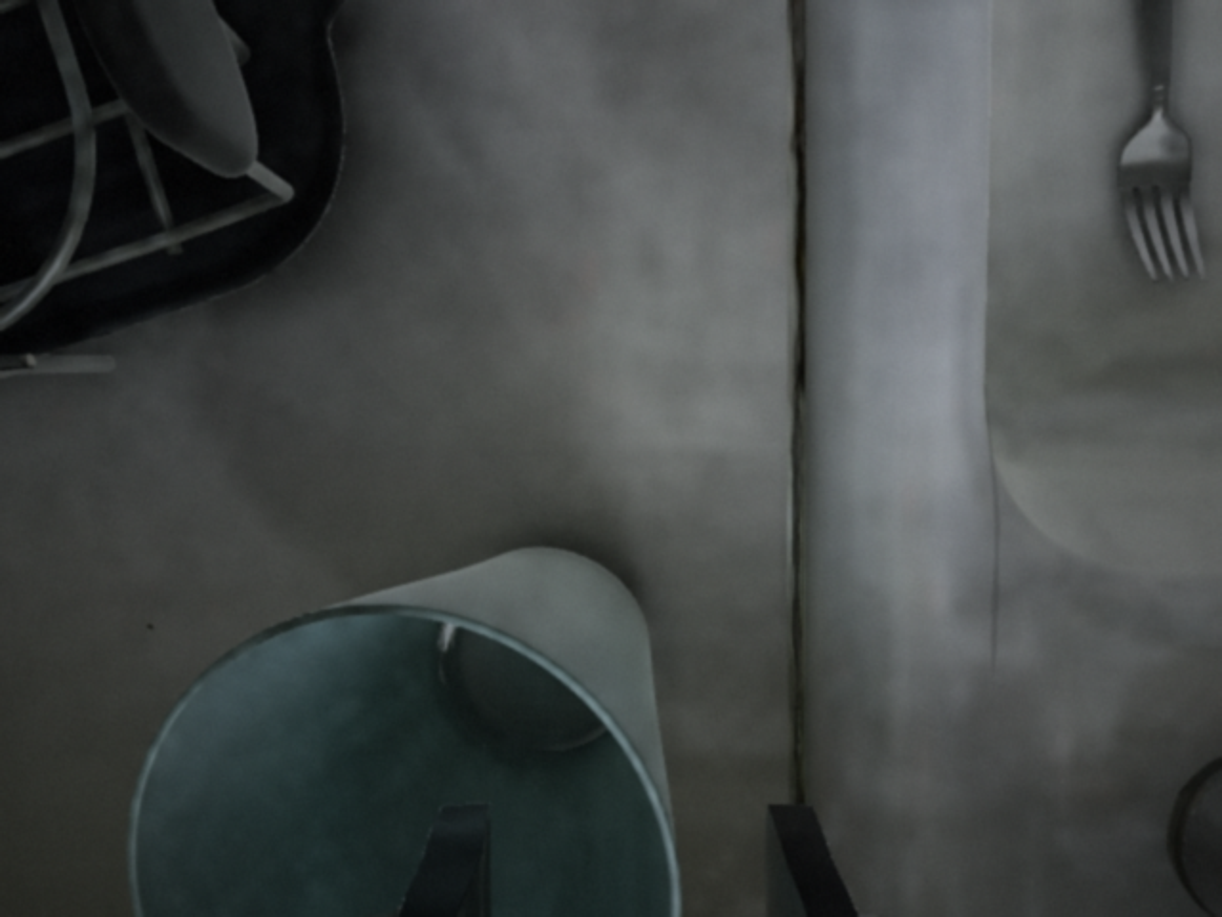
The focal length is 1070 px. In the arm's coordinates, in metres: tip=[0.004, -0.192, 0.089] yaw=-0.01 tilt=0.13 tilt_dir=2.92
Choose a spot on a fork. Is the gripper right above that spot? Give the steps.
Fork: pixel (1148, 151)
Where the gripper would land: (655, 744)
Gap right in the image ~ 0.173 m
Gap up in the image ~ 0.155 m
Image right, in the arm's axes = (cos(yaw), sin(yaw)) = (cos(-0.01), sin(-0.01)) = (1.000, -0.010)
Image up, in the arm's axes = (-sin(yaw), cos(yaw)) = (0.010, 1.000)
Move = gap right * image right + gap up * image up = 0.173 * (1.000, -0.010) + 0.155 * (0.010, 1.000) = (0.175, 0.153) m
Target = tip + move = (0.004, -0.192) + (0.175, 0.153) = (0.179, -0.039) m
Length of the move = sqrt(0.175**2 + 0.153**2) = 0.232 m
Lined up (within 0.02 m)? 0.232 >= 0.02, so no
